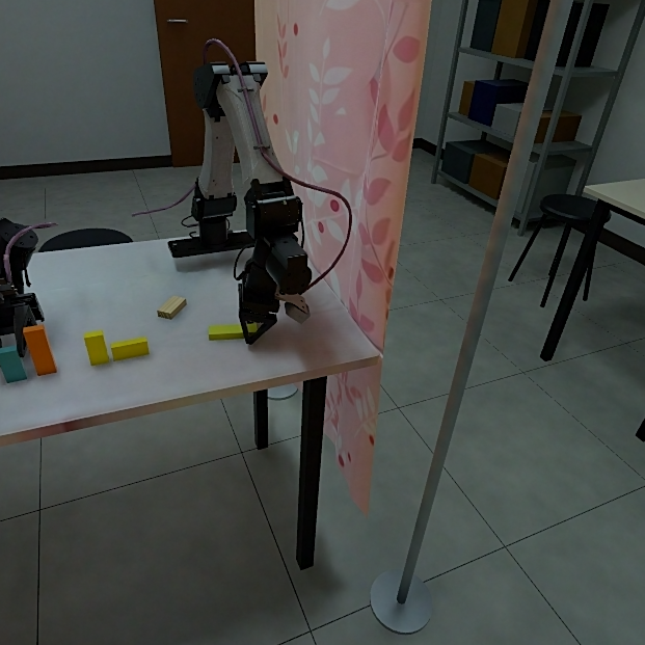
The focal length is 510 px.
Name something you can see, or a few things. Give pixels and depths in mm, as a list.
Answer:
- long yellow block (226,333): 944 mm
- teal block (9,357): 802 mm
- orange block (43,347): 817 mm

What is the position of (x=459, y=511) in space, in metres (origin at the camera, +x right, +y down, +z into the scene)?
(0.415, 0.572, 1.546)

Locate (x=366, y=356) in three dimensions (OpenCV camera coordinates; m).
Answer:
(0.079, 0.062, 0.931)

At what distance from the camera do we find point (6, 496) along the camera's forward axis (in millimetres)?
1507

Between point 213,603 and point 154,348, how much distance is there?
75.6 centimetres

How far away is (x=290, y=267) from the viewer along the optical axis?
0.789 metres

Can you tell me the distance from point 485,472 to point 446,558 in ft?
1.182

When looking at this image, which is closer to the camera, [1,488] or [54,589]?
[54,589]

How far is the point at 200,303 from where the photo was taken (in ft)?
3.437

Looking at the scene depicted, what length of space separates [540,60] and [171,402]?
0.695 metres

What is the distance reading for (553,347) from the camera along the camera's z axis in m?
2.147

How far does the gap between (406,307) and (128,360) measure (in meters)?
1.768

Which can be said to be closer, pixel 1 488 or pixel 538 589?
pixel 538 589

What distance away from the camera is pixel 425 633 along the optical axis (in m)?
1.254

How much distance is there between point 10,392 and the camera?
2.653ft

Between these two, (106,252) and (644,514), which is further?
(644,514)

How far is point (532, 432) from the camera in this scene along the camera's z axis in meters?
1.835

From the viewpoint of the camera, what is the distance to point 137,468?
1.614m
